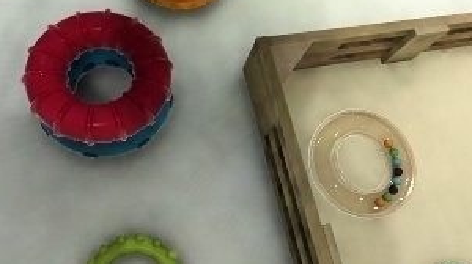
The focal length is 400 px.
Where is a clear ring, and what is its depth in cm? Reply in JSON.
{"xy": [400, 187], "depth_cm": 29.2}
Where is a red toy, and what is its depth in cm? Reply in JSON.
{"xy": [88, 35], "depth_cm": 26.5}
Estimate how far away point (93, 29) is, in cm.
26.5
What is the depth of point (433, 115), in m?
0.34
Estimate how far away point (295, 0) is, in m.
0.37
